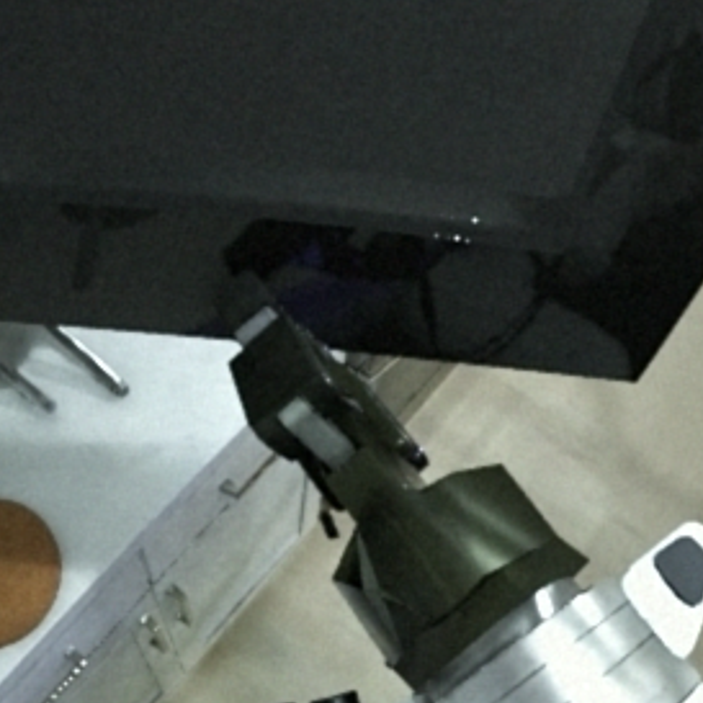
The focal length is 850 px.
(1) Guess how far the brown round disc at <3, 557> is from the lens. I need it in inches. Use a full sentence.
Solution: The range from the camera to the brown round disc at <3, 557> is 35.7 inches.
(2) Guess how far the point at <261, 673> is from the lens. I need it in inches. Use a full sentence.
Solution: The range from the camera to the point at <261, 673> is 69.4 inches.
(3) Guess how far the point at <112, 621> is from the lens. I need it in inches. Use a full sentence.
Solution: The range from the camera to the point at <112, 621> is 42.8 inches.
(4) Guess how far the point at <475, 603> is from the lens. I need it in inches. Use a full sentence.
Solution: The range from the camera to the point at <475, 603> is 9.8 inches.
